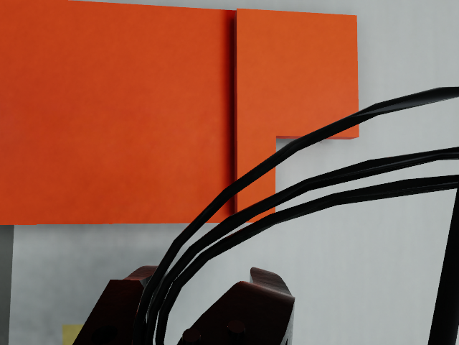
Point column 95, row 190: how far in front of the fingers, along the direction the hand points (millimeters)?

27 mm

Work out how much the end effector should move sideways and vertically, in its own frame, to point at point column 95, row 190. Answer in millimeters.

left: 51 mm / up: 26 mm

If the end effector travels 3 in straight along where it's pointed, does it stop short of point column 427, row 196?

no

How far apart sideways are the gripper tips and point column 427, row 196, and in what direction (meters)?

right: 0.123 m

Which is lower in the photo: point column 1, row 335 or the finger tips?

point column 1, row 335

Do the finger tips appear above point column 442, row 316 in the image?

yes

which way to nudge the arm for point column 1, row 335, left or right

left

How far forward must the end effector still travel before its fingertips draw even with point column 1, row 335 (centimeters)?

2.0 cm

